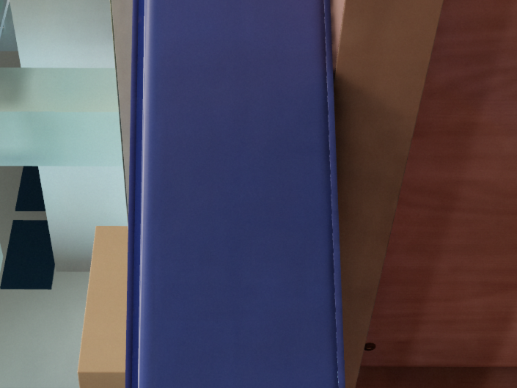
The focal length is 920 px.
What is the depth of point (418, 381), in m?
0.911
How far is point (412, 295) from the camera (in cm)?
83.9
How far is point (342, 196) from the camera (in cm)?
20.1
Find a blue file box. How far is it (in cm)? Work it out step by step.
Pixel: (207, 92)
Opposite edges: (127, 252), (340, 252)
Span in pixels = 340 - 127 = 213 px
Actual span ≈ 3.8 cm
Depth = focal length · actual span / span in pixels = 920 · 3.8 / 213 = 16.4 cm
